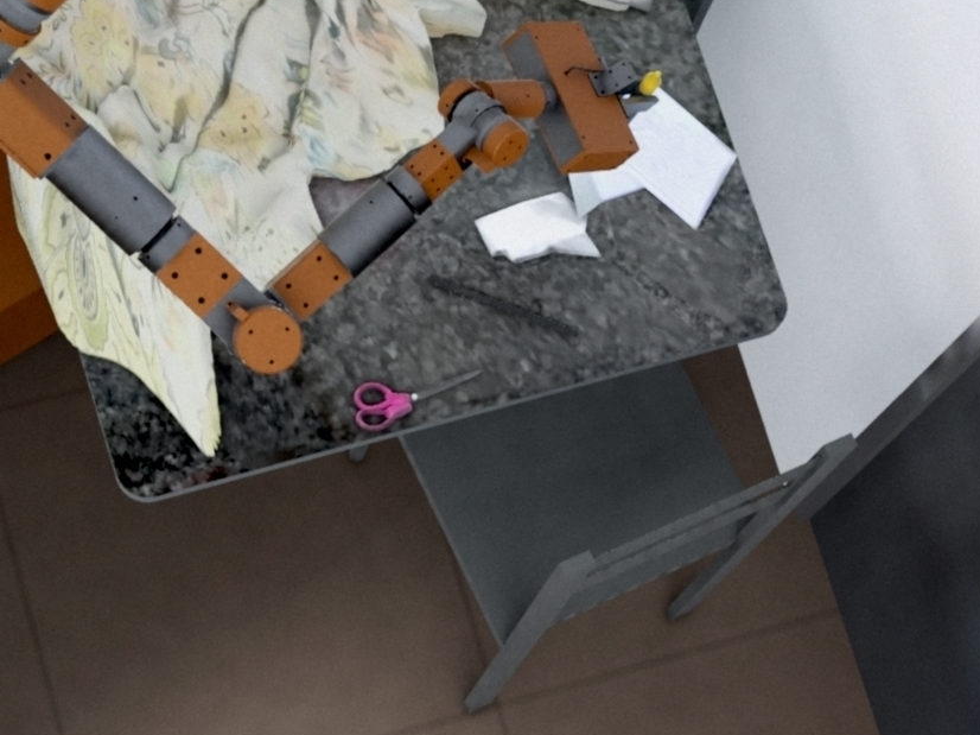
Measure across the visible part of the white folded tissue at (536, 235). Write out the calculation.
Real size ≈ 12.0 cm
Edges: (488, 249), (585, 222)
Size in the image = √((585 − 488)² + (249 − 222)²) = 101 px
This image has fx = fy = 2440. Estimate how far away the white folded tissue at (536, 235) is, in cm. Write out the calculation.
Distance = focal length × real size / size in the image = 2440 × 12.0 / 101 = 289.9 cm
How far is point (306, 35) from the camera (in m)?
2.82
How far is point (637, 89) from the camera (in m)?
2.66
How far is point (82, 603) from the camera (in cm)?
339.8
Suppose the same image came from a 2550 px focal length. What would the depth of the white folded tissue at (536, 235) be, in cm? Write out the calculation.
Distance = focal length × real size / size in the image = 2550 × 12.0 / 101 = 303.0 cm
